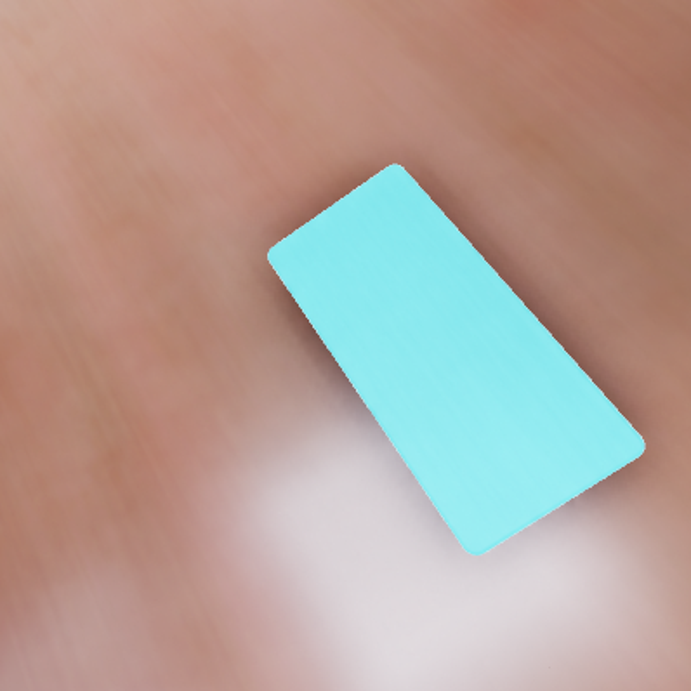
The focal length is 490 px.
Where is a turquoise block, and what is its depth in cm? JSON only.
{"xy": [360, 268], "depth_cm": 8.3}
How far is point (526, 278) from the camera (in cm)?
9.0
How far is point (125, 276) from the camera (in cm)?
11.1
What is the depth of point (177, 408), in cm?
10.0
